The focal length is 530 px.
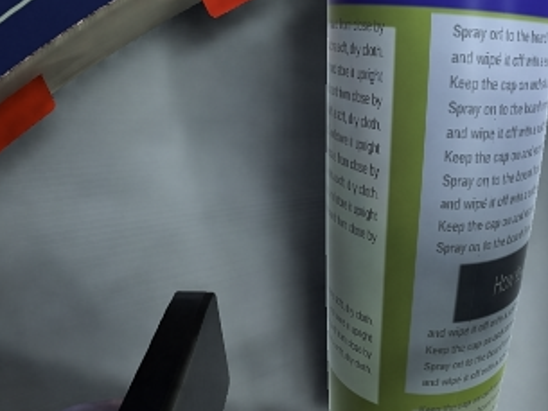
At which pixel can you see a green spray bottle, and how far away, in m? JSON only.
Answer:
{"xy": [424, 228], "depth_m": 0.099}

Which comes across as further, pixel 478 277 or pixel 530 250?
pixel 530 250

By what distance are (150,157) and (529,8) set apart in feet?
0.342

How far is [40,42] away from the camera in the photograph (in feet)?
0.309

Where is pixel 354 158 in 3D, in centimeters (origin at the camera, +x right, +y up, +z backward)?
(1.6, 0.9, -10.4)

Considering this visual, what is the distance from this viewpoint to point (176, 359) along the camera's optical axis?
0.070 m

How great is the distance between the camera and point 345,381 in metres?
0.127

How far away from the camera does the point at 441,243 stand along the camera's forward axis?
0.327 feet

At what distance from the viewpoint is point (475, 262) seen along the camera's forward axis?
101mm

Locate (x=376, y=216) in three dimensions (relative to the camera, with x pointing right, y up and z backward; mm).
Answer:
(20, -2, -104)

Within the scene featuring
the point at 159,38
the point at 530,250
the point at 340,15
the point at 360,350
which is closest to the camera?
the point at 340,15

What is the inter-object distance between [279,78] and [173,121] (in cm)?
3.3

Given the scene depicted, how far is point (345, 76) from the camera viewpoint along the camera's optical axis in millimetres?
101

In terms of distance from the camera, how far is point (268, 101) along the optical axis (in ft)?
0.494

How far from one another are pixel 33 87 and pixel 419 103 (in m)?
0.084

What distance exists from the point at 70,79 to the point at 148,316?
0.072m

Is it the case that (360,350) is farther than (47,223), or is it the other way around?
(47,223)

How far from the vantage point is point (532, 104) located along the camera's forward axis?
3.63 inches
